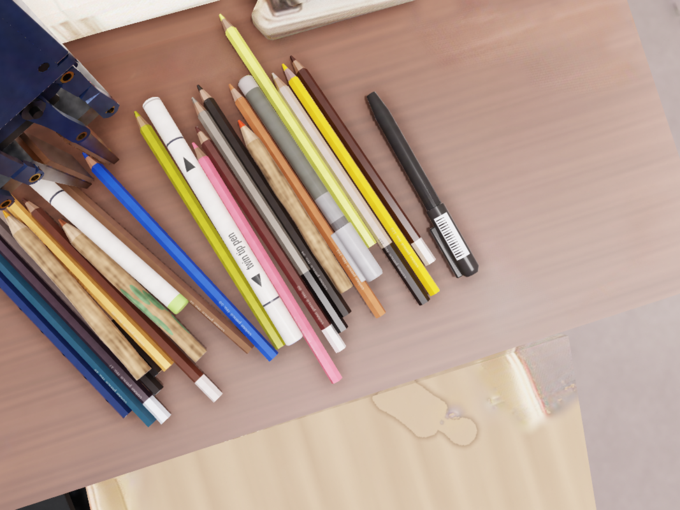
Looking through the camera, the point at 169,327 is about 11.5 inches away.
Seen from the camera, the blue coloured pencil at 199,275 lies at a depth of 11.7 inches.
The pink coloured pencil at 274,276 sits 11.8 inches from the camera.
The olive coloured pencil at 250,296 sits 11.8 inches from the camera.
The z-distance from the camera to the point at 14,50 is 6.3 inches.
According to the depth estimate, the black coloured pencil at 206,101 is 11.8 inches from the camera.
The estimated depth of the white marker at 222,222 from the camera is 11.6 inches.
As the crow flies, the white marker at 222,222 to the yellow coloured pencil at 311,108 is 3.4 inches.
